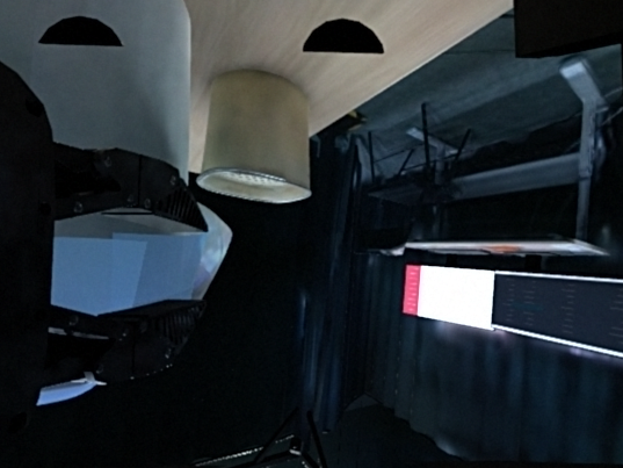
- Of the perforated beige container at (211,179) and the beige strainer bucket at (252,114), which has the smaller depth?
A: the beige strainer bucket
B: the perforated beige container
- A
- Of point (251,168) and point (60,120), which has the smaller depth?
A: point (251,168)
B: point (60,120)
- B
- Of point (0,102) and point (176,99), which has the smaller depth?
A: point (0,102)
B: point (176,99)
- A
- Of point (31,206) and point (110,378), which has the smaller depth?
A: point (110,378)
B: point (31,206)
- B
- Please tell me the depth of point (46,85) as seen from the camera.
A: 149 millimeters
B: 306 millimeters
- A
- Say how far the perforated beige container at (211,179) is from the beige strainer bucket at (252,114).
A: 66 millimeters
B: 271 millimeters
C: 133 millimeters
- C
